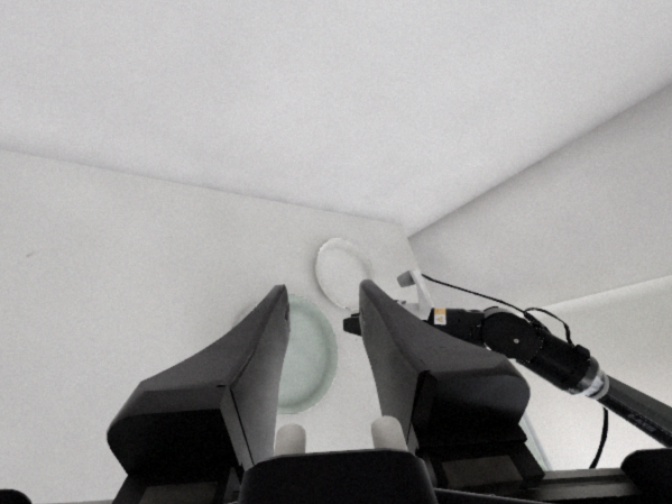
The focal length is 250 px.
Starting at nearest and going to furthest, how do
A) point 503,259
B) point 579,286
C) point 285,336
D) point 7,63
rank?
point 285,336 → point 7,63 → point 579,286 → point 503,259

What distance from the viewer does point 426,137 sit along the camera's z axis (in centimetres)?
53.3

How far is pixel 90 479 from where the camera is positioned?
0.250 metres

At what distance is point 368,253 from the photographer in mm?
721

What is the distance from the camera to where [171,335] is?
0.349 meters

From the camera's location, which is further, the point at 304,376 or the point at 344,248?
the point at 344,248

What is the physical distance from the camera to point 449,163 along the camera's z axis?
64.2cm

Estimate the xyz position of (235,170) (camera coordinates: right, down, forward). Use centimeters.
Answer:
(-19.2, -15.3, 46.9)

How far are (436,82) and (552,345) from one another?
414 mm

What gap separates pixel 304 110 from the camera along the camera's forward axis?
39.8 centimetres

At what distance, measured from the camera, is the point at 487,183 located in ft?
2.621

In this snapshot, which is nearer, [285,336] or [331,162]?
[285,336]

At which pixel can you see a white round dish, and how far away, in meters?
[333,259], 0.616 meters

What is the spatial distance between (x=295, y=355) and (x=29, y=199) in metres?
0.427

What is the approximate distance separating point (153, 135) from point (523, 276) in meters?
0.940

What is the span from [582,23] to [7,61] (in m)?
0.731

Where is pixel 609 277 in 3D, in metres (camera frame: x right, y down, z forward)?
(0.655, 0.064, 0.639)

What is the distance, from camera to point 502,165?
722 millimetres
